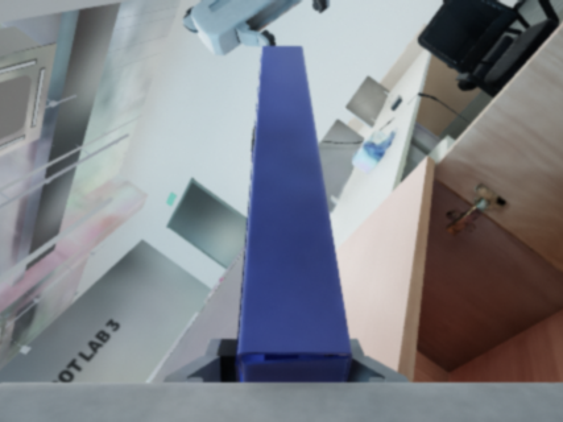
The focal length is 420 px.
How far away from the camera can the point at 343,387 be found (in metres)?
0.129

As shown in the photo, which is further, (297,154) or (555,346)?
(555,346)

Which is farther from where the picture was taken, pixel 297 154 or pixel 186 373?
pixel 297 154

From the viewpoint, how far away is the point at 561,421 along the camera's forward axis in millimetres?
115

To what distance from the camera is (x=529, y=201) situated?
77.2cm

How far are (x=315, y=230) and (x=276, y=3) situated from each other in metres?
0.473

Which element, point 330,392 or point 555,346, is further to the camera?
point 555,346

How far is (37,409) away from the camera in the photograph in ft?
0.382

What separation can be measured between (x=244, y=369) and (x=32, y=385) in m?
0.066

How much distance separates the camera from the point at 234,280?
180.3 centimetres

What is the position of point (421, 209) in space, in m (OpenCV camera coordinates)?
(0.211, -0.003, 0.637)

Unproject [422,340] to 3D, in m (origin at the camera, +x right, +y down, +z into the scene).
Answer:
(0.339, 0.312, 1.012)

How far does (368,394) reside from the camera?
125mm

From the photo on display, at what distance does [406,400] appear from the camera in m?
0.123

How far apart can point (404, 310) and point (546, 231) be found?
48.7 cm

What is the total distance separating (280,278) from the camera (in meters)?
0.162

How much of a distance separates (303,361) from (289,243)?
0.053 meters
